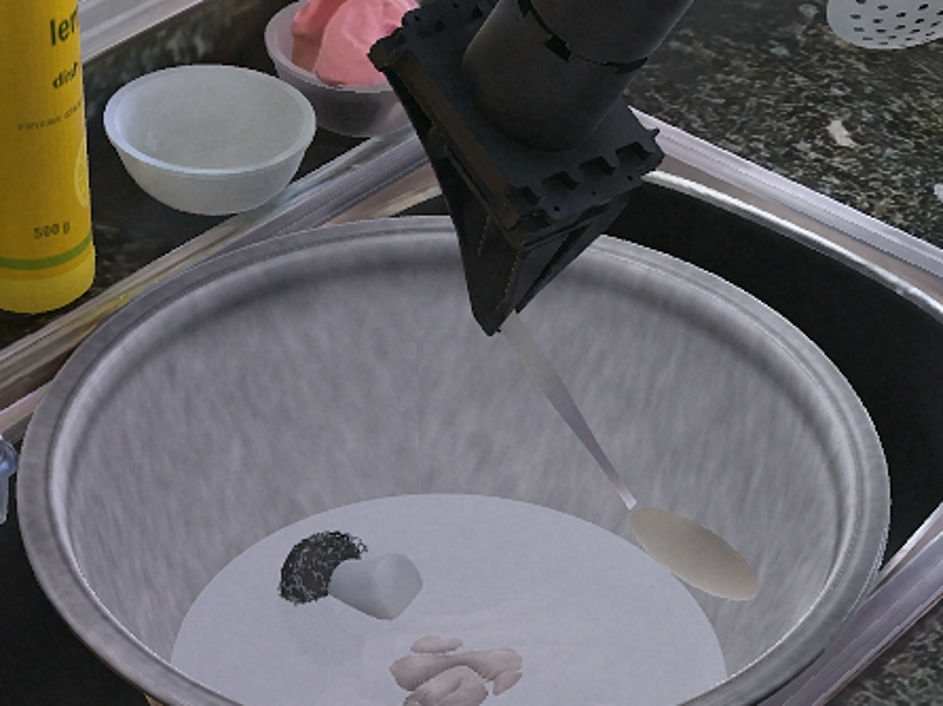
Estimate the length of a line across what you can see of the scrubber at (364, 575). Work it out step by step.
Actual span ≈ 6.2 cm
Edge pixels: (283, 563), (422, 584)
Span in the image = √((422 - 283)² + (584 - 563)²) = 141 px
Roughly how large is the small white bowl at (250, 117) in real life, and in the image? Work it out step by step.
Actual span ≈ 9.1 cm
Edge pixels: (110, 140), (312, 140)
Span in the image = 312 - 110 = 202 px
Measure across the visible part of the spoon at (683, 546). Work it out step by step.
Actual span ≈ 5.9 cm
Edge pixels: (634, 513), (756, 595)
Span in the image = √((756 - 634)² + (595 - 513)²) = 147 px
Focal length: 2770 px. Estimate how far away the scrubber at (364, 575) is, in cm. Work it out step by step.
Distance from the camera = focal length × actual span / span in the image = 2770 × 6.2 / 141 = 121.8 cm
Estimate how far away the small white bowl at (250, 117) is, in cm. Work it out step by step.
Distance from the camera = focal length × actual span / span in the image = 2770 × 9.1 / 202 = 124.8 cm
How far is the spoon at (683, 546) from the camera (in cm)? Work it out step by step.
Distance from the camera = focal length × actual span / span in the image = 2770 × 5.9 / 147 = 111.2 cm
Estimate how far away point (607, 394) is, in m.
1.267
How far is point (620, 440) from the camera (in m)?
1.269
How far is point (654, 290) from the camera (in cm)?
124.3
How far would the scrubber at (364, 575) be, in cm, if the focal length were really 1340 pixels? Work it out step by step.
Distance from the camera = focal length × actual span / span in the image = 1340 × 6.2 / 141 = 58.9 cm
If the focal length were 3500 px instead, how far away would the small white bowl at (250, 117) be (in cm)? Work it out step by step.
Distance from the camera = focal length × actual span / span in the image = 3500 × 9.1 / 202 = 157.7 cm
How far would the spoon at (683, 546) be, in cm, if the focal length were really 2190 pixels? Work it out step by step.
Distance from the camera = focal length × actual span / span in the image = 2190 × 5.9 / 147 = 87.9 cm
